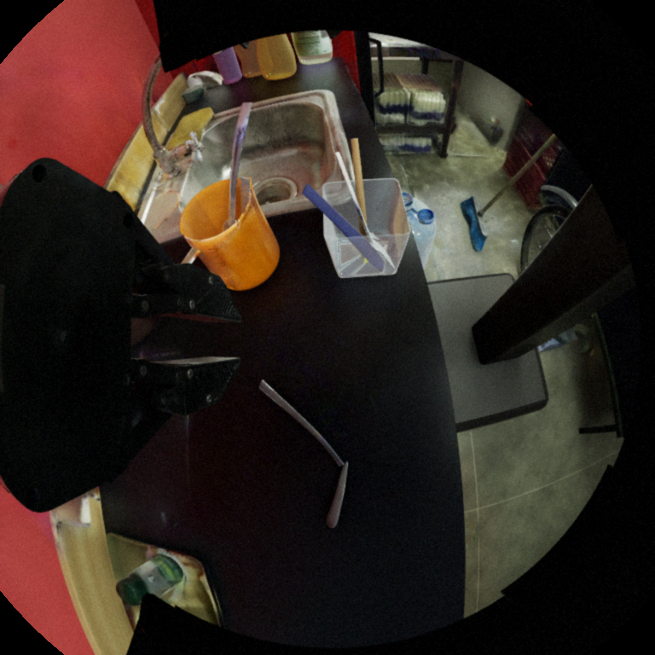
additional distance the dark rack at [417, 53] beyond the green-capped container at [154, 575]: 692mm.
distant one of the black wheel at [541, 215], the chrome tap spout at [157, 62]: The black wheel.
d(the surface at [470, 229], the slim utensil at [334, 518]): 1486mm.
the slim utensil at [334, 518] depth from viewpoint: 221mm.
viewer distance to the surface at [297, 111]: 505mm.
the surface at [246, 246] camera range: 260mm.
